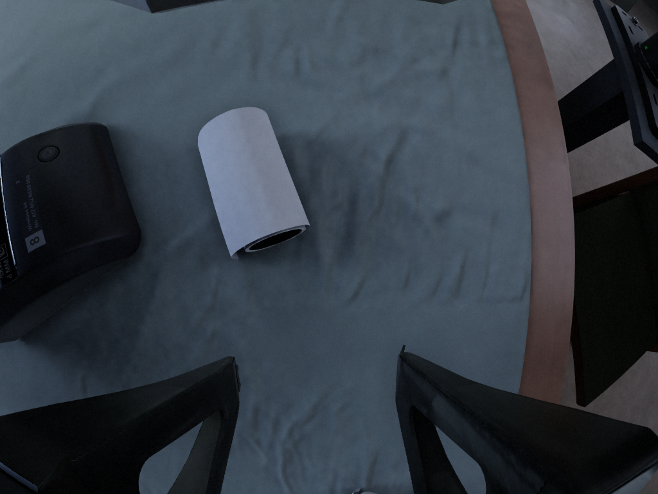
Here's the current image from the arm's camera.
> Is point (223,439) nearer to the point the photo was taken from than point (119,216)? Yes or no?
yes
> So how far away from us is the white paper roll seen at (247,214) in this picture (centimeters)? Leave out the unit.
11.7
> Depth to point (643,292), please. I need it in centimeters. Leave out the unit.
40.3
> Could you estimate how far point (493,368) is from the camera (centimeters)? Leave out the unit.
14.8
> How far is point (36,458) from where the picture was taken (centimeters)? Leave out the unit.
1.9
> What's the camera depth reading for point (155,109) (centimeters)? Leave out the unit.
15.2
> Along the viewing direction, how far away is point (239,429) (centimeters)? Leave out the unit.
13.6
